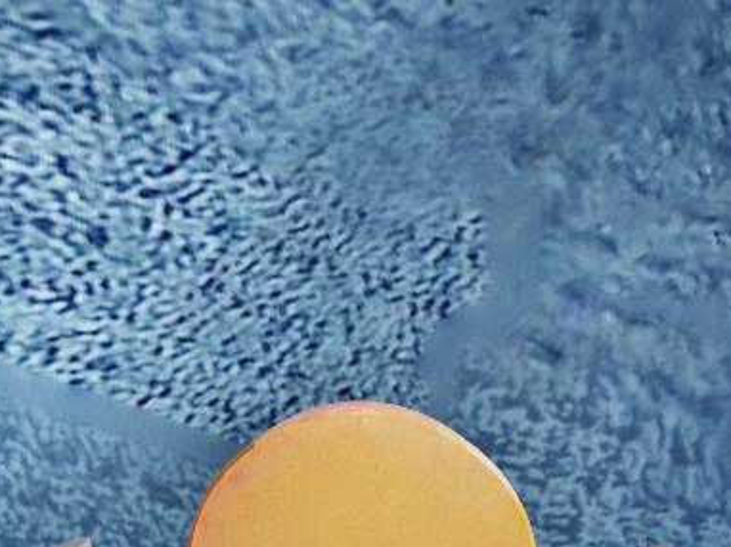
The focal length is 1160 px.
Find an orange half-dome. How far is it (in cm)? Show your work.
Position in the image: (280, 546)
Edge pixels: (187, 544), (535, 544)
Size in the image = 535 - 187 = 348 px
True size: about 3.9 cm
Distance = focal length * true size / size in the image = 1160 * 3.9 / 348 = 13.0 cm
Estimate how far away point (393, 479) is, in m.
0.128
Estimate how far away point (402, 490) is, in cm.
12.8
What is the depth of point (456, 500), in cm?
12.8
